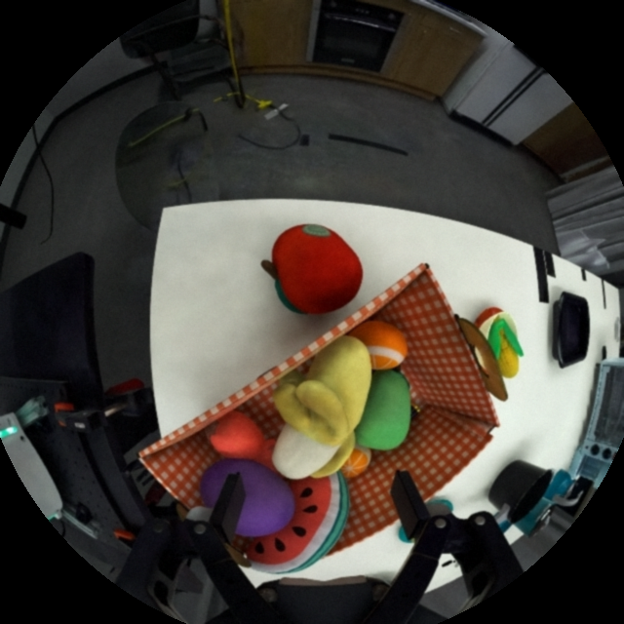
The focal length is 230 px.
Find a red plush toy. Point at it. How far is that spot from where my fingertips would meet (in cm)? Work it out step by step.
Where the fingertips would meet: at (318, 474), depth ≈ 11.5 cm
Red plush toy: at (318, 255), depth ≈ 15.6 cm
Ahead = object depth − fingertip depth = 15.6 − 11.5 = 4.1 cm
Right of the fingertips ≈ 0.0 cm
Down from the fingertips ≈ -13.5 cm
Distance = √(ahead² + right² + down²) = √(4.1² + 0.0² + (-13.5)²) = 14.1 cm
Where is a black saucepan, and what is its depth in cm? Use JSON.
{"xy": [518, 470], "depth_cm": 22.2}
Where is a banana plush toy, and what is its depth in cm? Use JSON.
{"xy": [335, 395], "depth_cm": 13.7}
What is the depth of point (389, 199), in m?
1.069
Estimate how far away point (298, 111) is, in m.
1.053
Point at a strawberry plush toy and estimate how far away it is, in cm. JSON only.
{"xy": [235, 443], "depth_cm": 16.0}
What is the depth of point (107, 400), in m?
0.206
